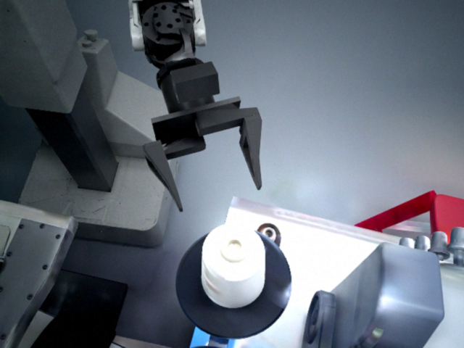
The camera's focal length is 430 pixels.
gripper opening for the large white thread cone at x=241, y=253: 6.4 cm
